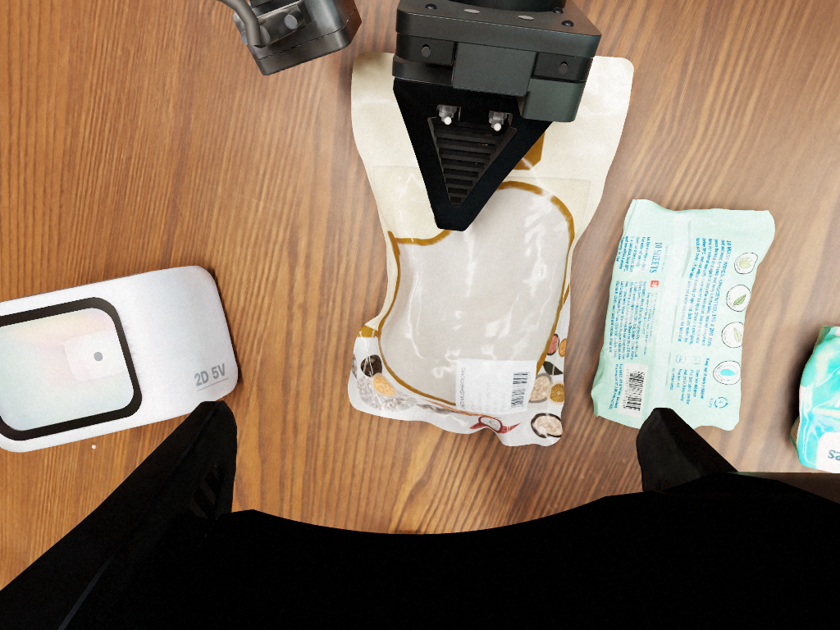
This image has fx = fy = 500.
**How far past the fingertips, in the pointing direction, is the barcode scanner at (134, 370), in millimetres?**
About 116 millimetres, forward only.

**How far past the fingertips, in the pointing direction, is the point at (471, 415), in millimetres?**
About 98 millimetres, forward only.

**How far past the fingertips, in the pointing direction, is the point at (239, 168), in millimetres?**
About 227 millimetres, forward only.

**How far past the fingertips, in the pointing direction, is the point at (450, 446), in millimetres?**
About 102 millimetres, forward only.

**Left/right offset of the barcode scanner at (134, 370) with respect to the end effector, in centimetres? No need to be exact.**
That's 17 centimetres left.

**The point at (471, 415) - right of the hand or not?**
yes

